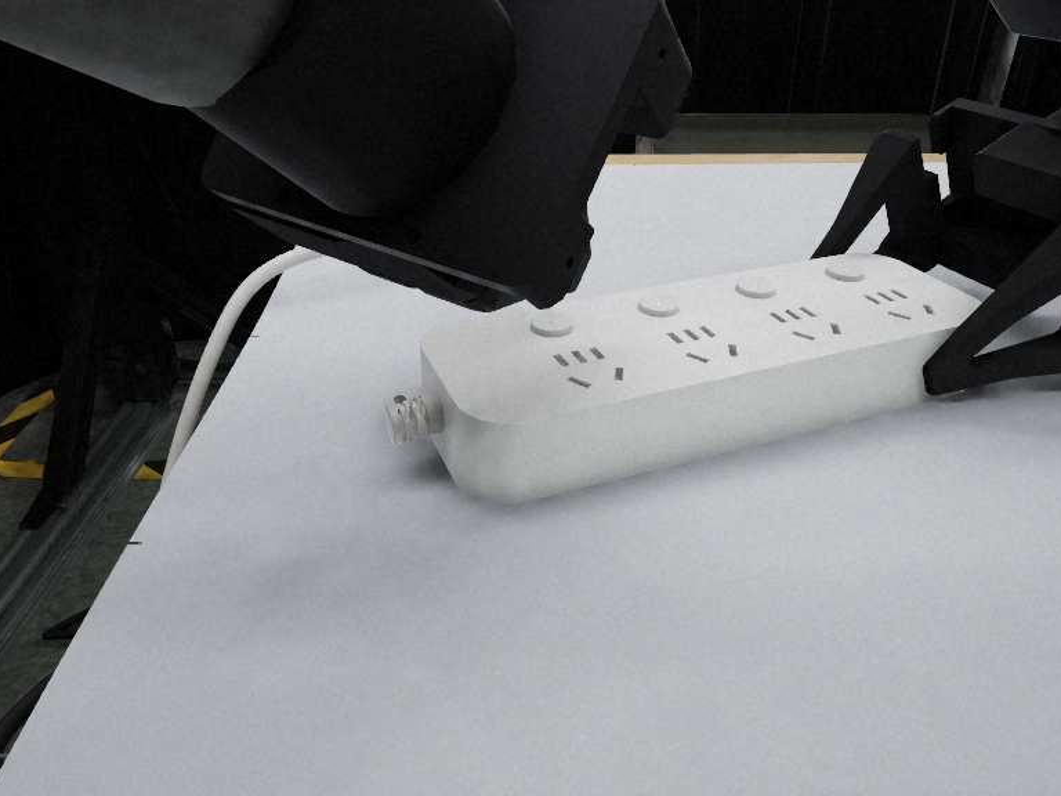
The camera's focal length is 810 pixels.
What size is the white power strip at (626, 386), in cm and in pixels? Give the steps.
Real span: about 19.4 cm
Endpoints: (388, 428), (953, 331)
Span in the image = sqrt((953 - 388)^2 + (428 - 331)^2) = 573 px
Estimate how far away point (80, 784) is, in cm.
16.2
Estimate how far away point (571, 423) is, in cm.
23.4
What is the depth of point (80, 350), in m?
1.20
